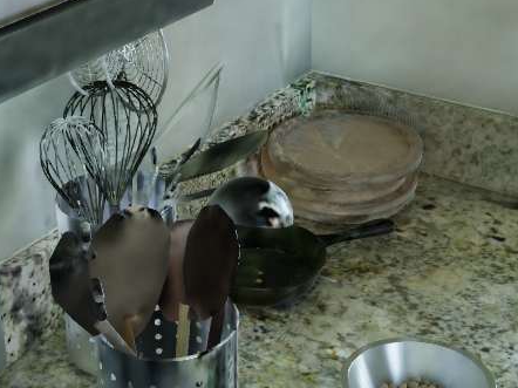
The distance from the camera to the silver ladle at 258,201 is 1.1 metres.
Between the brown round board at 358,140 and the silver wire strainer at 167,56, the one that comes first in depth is the silver wire strainer.
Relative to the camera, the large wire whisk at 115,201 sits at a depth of 1.2 metres.
